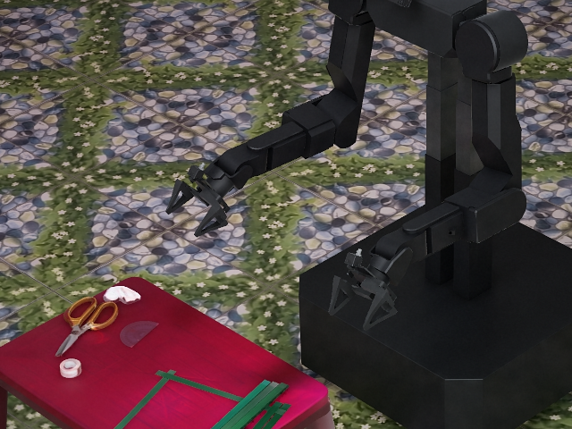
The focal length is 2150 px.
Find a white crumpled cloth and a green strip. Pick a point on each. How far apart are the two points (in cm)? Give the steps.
White crumpled cloth: pixel (125, 294), depth ≈ 474.4 cm
Green strip: pixel (230, 416), depth ≈ 435.9 cm
Offset across the image ≈ 33.5 cm
Depth offset = 474.4 - 435.9 = 38.5 cm
Straight-line distance = sqrt(offset across the image^2 + depth offset^2) = sqrt(33.5^2 + 38.5^2) = 51.0 cm
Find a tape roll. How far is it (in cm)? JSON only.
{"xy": [71, 369], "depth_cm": 450.3}
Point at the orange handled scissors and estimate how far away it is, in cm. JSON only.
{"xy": [74, 334], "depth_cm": 462.5}
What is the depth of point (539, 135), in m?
6.232
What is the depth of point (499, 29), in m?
4.525
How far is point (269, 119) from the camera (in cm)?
636.7
